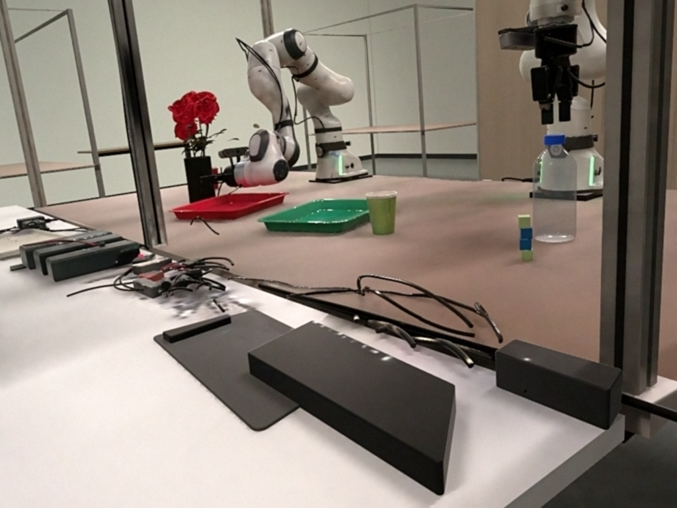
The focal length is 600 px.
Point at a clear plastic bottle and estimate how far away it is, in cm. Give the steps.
Pixel: (545, 178)
Edge pixels: (555, 145), (555, 242)
Span in pixels = 242 - 145 = 97 px
Real span: about 18.6 cm
Depth = focal length * real span / span in pixels = 600 * 18.6 / 97 = 115.1 cm
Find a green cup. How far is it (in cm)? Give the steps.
Pixel: (384, 206)
Edge pixels: (368, 213), (395, 213)
Span in pixels = 395 - 368 = 27 px
Real span: about 6.0 cm
Depth = focal length * real span / span in pixels = 600 * 6.0 / 27 = 133.3 cm
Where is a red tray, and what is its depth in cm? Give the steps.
Pixel: (252, 202)
Edge pixels: (171, 208), (276, 205)
Span in pixels = sqrt((276 - 171)^2 + (208 - 205)^2) = 105 px
Real span: about 32.4 cm
Depth = focal length * real span / span in pixels = 600 * 32.4 / 105 = 185.1 cm
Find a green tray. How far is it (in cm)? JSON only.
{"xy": [348, 210], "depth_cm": 171.9}
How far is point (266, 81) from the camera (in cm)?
195.4
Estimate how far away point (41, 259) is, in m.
1.264
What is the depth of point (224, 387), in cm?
67.2
